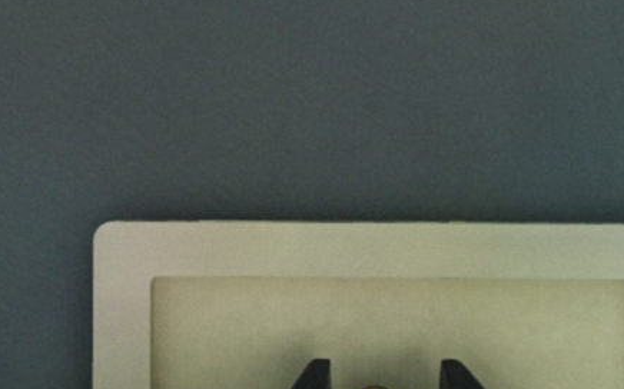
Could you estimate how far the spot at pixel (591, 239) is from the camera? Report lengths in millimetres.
135 mm.

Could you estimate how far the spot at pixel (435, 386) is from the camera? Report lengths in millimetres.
141 mm.

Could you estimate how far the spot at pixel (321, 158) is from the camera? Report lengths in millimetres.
144 mm.

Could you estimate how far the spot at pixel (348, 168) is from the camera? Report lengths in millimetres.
144 mm.

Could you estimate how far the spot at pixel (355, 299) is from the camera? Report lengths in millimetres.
141 mm.

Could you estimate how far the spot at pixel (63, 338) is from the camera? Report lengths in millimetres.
149 mm.

